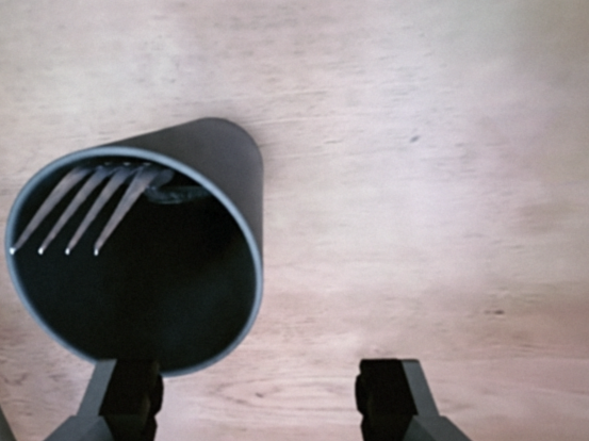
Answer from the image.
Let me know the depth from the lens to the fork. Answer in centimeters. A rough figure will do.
About 11 cm.
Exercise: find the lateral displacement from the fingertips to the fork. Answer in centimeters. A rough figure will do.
Left: 3 cm.
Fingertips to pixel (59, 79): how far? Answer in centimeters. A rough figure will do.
About 25 cm.
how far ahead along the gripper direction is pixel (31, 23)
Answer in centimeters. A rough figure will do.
About 21 cm.
